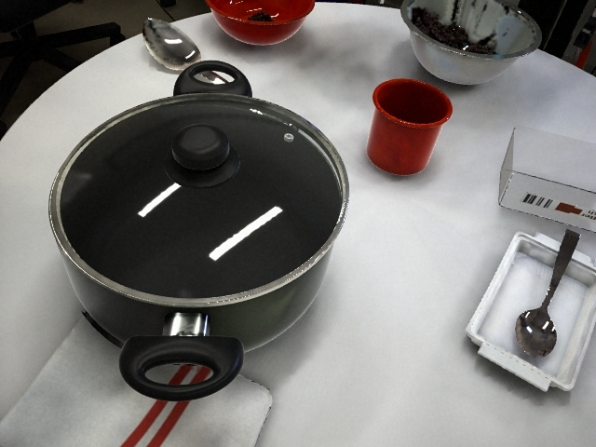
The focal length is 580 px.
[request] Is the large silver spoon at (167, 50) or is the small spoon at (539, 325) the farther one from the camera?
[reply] large silver spoon
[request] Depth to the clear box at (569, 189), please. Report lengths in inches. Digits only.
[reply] 24.1
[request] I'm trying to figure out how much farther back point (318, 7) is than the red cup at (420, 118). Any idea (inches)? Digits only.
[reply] 9.8
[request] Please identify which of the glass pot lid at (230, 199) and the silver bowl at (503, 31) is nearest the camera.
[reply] glass pot lid
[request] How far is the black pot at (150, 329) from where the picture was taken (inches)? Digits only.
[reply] 17.2
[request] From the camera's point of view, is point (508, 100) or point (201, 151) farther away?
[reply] point (508, 100)
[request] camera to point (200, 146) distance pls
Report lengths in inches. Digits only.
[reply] 17.5
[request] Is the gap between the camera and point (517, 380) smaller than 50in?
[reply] yes
